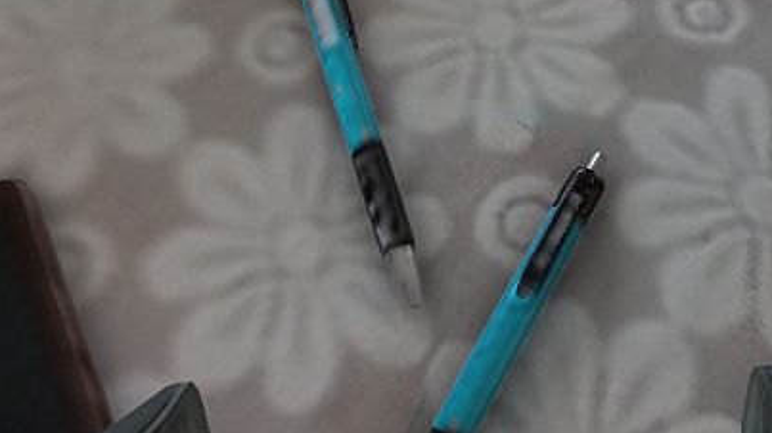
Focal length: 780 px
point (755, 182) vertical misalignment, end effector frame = 42 mm down
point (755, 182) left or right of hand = right
